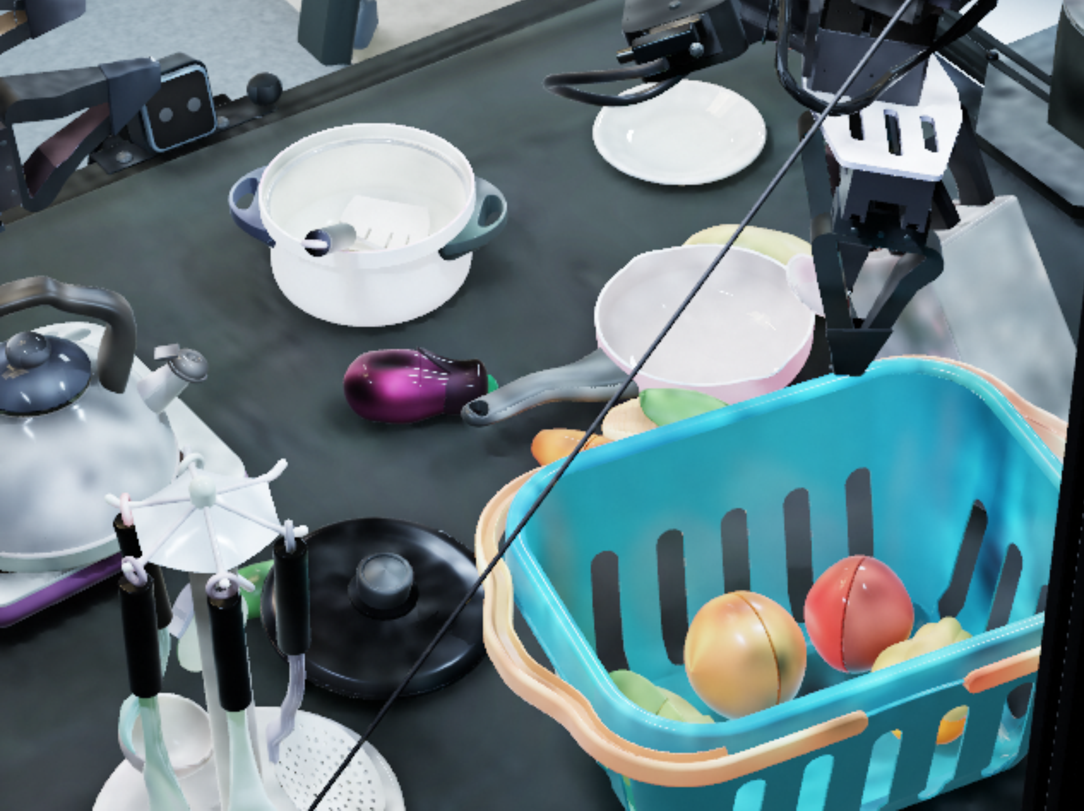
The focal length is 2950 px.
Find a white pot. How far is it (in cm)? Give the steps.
Position in the image: (416, 168)
Edges: (279, 283), (464, 157)
Apparent span = sqrt((464 - 279)**2 + (283 - 157)**2) = 224 px
True span ~ 12.2 cm
Depth = focal length * true span / apparent span = 2950 * 12.2 / 224 = 160.7 cm
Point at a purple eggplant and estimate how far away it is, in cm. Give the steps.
Position in the image: (423, 390)
Edges: (342, 389), (494, 381)
Apparent span = sqrt((494 - 342)**2 + (389 - 381)**2) = 152 px
True span ~ 7.7 cm
Depth = focal length * true span / apparent span = 2950 * 7.7 / 152 = 149.4 cm
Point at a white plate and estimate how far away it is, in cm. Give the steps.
Position in the image: (644, 146)
Edges: (592, 132), (765, 132)
Apparent span = 765 - 592 = 173 px
True span ~ 9.9 cm
Depth = focal length * true span / apparent span = 2950 * 9.9 / 173 = 168.8 cm
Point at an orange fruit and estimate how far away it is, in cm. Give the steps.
Position in the image: (738, 628)
Edges: (686, 671), (802, 633)
Apparent span = sqrt((802 - 686)**2 + (671 - 633)**2) = 122 px
True span ~ 5.5 cm
Depth = focal length * true span / apparent span = 2950 * 5.5 / 122 = 133.0 cm
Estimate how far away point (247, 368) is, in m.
1.539
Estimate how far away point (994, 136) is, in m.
1.668
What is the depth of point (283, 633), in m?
1.200
